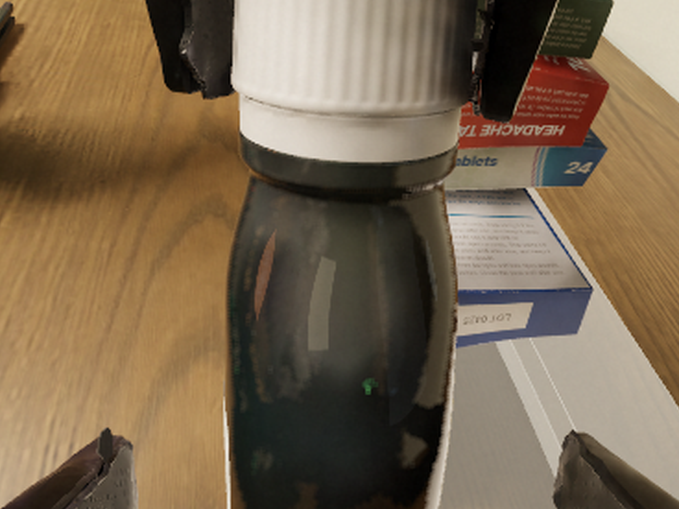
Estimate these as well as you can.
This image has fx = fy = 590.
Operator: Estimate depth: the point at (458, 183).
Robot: About 23.7 centimeters from the camera.
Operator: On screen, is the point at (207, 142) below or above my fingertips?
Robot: The point at (207, 142) appears above the fingertips in the photo.
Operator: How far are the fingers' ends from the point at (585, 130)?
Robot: 17.5 centimeters, roughly.
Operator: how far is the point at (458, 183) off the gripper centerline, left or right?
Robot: 4.3 centimeters to the right.
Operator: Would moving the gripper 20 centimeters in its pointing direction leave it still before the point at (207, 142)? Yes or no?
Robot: yes
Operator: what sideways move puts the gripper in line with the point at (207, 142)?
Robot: My estimate is 11.1 centimeters to the left.
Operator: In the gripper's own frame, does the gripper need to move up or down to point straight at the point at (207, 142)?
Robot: Move down.
